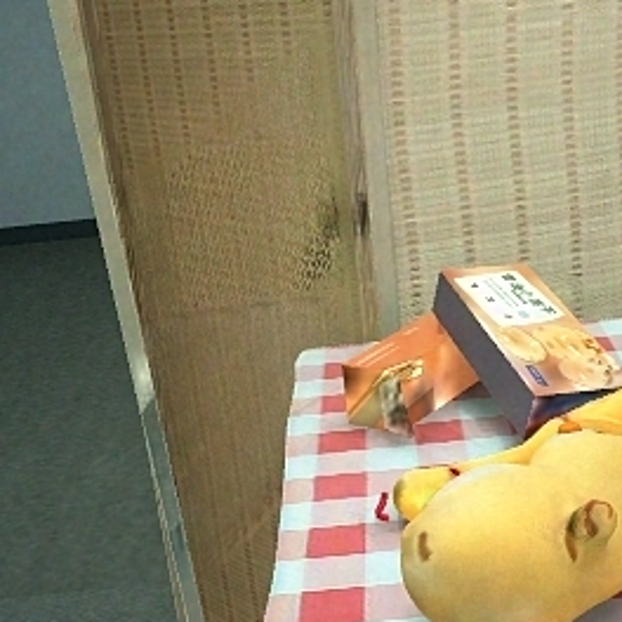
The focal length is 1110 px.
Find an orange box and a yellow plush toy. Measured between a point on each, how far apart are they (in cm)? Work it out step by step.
Orange box: pixel (406, 392), depth ≈ 92.0 cm
Yellow plush toy: pixel (481, 566), depth ≈ 57.1 cm
Offset in the image plane ≈ 8.1 cm
Depth offset = 92.0 - 57.1 = 34.9 cm
Distance = √(offset in the image plane² + depth offset²) = √(8.1² + 34.9²) = 35.8 cm
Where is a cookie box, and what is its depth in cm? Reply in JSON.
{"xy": [568, 375], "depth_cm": 86.3}
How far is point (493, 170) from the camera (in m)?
1.216
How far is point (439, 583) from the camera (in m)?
0.580
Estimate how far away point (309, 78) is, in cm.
119.8
